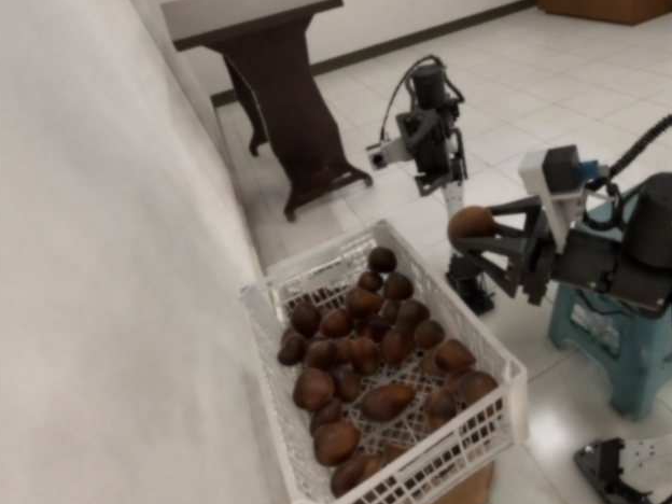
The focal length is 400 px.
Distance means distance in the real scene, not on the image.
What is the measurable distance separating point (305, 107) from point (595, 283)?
1.365 metres

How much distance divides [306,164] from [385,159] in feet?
3.150

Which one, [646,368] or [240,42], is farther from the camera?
[240,42]

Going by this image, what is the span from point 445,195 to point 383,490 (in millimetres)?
726

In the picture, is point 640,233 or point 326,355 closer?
point 640,233

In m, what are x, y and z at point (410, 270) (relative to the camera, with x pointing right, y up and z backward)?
(0.129, -0.032, -0.685)

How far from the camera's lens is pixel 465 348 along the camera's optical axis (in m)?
0.548

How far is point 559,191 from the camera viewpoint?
1.006 feet

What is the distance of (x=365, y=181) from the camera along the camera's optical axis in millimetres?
1755

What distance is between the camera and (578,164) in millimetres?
301

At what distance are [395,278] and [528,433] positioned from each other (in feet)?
1.039

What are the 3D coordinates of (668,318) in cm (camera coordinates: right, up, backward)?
(56.9, -11.6, -57.8)

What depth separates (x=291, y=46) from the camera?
142.6 centimetres

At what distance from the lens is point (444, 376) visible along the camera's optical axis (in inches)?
24.15

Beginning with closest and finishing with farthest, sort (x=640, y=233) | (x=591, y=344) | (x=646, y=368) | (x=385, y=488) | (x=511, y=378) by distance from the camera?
(x=640, y=233) → (x=511, y=378) → (x=385, y=488) → (x=646, y=368) → (x=591, y=344)

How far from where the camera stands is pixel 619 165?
27.9 centimetres

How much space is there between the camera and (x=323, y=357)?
63.3 cm
